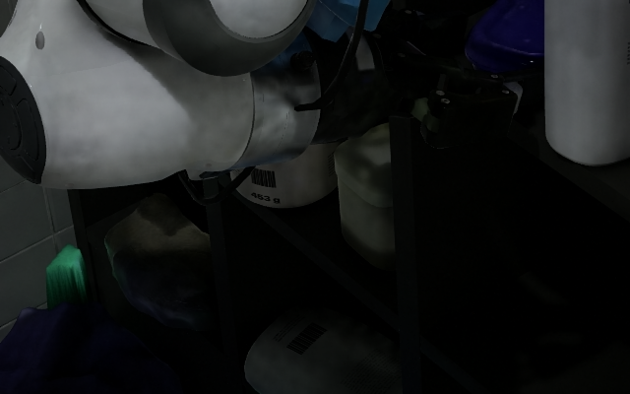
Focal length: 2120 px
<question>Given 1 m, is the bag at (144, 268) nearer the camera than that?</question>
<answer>No.</answer>
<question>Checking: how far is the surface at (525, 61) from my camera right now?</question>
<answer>1.29 m from the camera.</answer>
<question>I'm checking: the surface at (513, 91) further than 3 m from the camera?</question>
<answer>No.</answer>
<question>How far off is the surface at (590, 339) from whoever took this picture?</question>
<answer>Approximately 1.50 m.</answer>
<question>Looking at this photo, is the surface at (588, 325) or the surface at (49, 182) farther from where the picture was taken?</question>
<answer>Farther: the surface at (588, 325)</answer>
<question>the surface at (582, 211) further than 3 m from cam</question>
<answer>No.</answer>
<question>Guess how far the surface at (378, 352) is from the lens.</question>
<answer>It's about 1.76 m away.</answer>
